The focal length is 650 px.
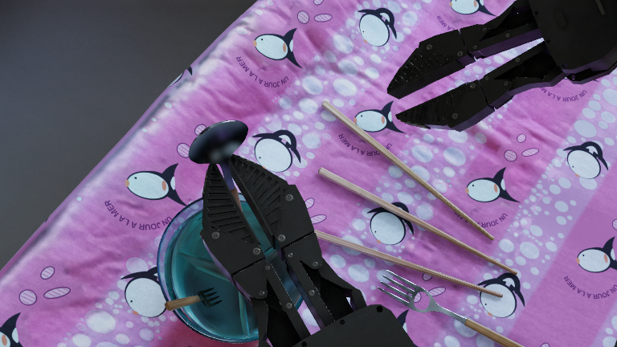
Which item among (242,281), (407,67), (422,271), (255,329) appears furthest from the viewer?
(422,271)

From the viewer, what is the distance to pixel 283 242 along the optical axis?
0.397 metres

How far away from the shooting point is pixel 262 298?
381 mm

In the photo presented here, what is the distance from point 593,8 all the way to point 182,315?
40.0 centimetres

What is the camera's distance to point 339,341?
35.5 centimetres

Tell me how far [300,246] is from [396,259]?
0.309 meters

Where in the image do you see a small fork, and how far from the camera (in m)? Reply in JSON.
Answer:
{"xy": [193, 299], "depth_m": 0.562}

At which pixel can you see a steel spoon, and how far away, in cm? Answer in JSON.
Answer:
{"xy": [230, 132], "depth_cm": 39.9}

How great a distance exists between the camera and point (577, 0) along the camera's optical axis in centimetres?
47.3

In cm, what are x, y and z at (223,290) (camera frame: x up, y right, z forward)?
(-11.9, -8.6, 65.6)

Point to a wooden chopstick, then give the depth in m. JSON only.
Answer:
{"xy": [386, 257], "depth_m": 0.685}

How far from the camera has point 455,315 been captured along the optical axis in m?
0.674

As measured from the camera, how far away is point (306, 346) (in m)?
0.354

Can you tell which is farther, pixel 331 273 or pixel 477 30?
pixel 477 30

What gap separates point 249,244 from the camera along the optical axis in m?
0.397

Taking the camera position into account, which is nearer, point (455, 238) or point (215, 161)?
point (215, 161)

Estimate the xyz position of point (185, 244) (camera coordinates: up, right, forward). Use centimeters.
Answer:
(-6.5, -11.2, 59.3)

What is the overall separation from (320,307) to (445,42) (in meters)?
0.267

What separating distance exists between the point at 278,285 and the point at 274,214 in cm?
4.7

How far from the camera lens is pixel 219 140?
0.403m
